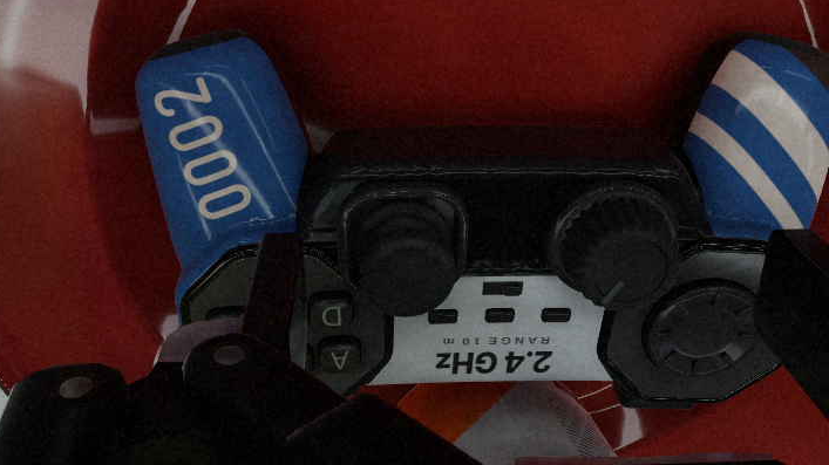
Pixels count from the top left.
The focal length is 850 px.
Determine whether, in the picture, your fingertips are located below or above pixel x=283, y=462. Above.
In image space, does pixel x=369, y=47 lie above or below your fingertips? Above.
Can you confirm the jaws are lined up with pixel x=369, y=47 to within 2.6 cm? No.
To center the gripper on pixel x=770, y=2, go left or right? right
